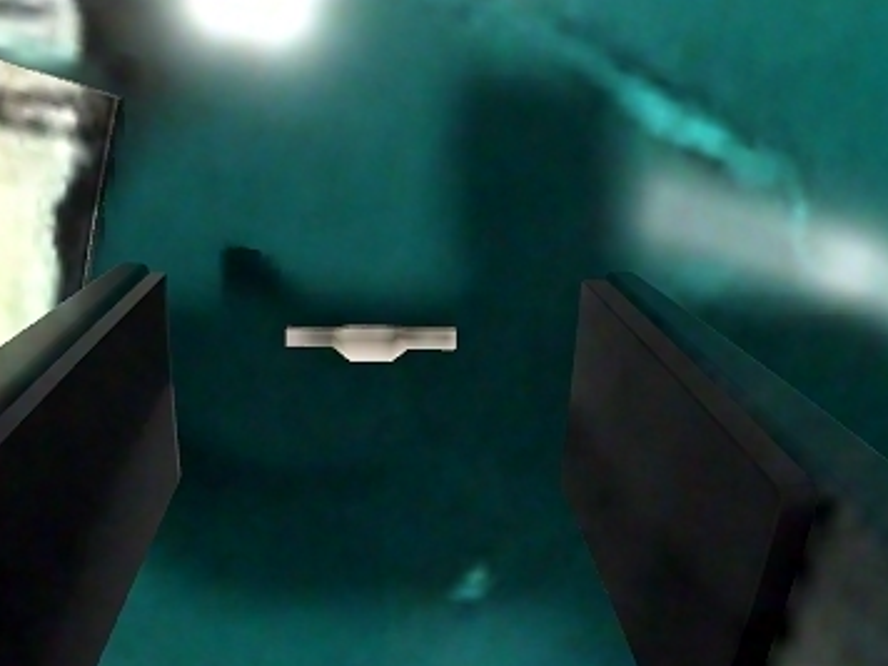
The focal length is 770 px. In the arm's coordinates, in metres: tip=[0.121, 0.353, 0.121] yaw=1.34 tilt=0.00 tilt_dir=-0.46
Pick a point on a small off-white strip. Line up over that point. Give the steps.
Small off-white strip: pixel (342, 337)
Where the gripper would land: (375, 299)
Offset right in the image ≈ -0.005 m
Offset up in the image ≈ -0.006 m
Image right, in the arm's axes = (cos(yaw), sin(yaw)) = (cos(1.34), sin(1.34)) = (0.229, 0.973)
Image up, in the arm's axes = (-sin(yaw), cos(yaw)) = (-0.973, 0.229)
Move = offset right · image right + offset up · image up = -0.005 · (0.229, 0.973) + (-0.006) · (-0.973, 0.229) = (0.005, -0.006) m
Target = tip + move = (0.121, 0.353) + (0.005, -0.006) = (0.126, 0.347) m
Distance to move = √(0.005² + (-0.006)²) = 0.008 m
Lined up to begin with (within 0.02 m)? 0.008 < 0.02, so yes
